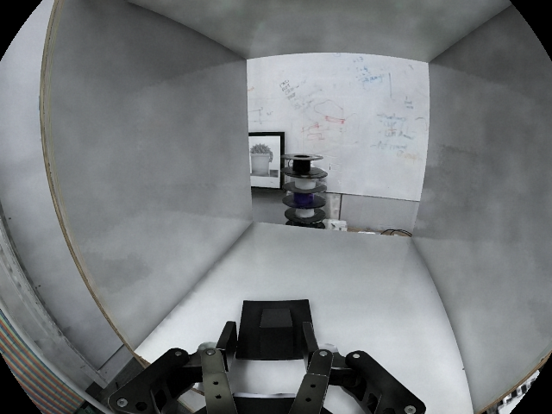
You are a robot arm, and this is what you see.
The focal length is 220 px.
the spot at pixel [160, 127] ↔ the filament spool near [299, 184] distance	81 centimetres
the spot at pixel [385, 172] ↔ the spot at pixel [403, 221] distance	31 centimetres
the spot at pixel [498, 237] ↔ the spot at pixel [134, 116] distance	30 centimetres
the spot at pixel [149, 172] ↔ the spot at pixel [149, 354] distance	16 centimetres
closest to lens, the spot at pixel [498, 237] or the spot at pixel [385, 172]	The spot at pixel [498, 237]
